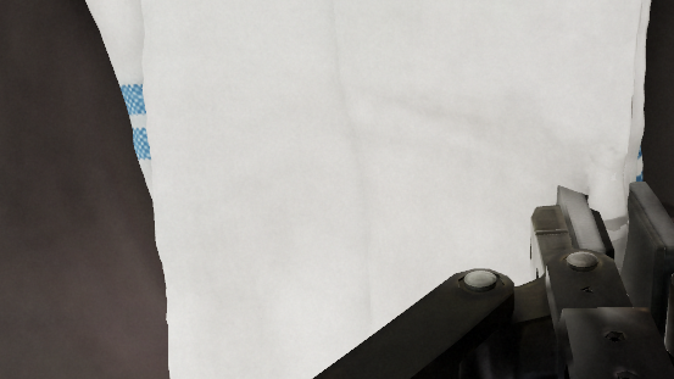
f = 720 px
Which has the lower depth value, pixel (x=503, y=71) or pixel (x=332, y=155)?
pixel (x=503, y=71)

Please tell me the depth of pixel (x=279, y=9) as seen from the camera. (in centimetres)
20.2

Which lies at the greater depth: pixel (x=507, y=255) or pixel (x=185, y=280)?
pixel (x=185, y=280)

